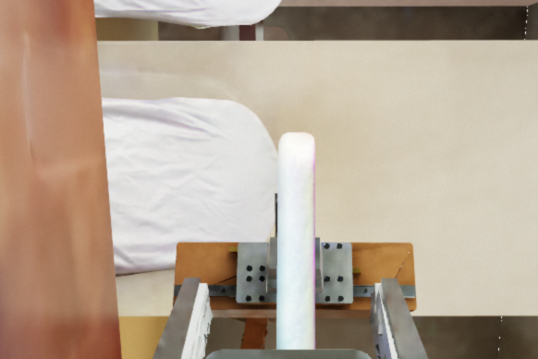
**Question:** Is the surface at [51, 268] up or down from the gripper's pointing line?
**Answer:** Down

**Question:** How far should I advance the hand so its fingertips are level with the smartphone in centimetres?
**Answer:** 1.0 cm

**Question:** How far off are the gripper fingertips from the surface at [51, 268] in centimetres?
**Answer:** 37.1 cm

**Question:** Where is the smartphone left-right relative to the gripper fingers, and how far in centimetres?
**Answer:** Right by 0.4 cm

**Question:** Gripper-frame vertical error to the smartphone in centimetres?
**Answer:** Up by 3.2 cm

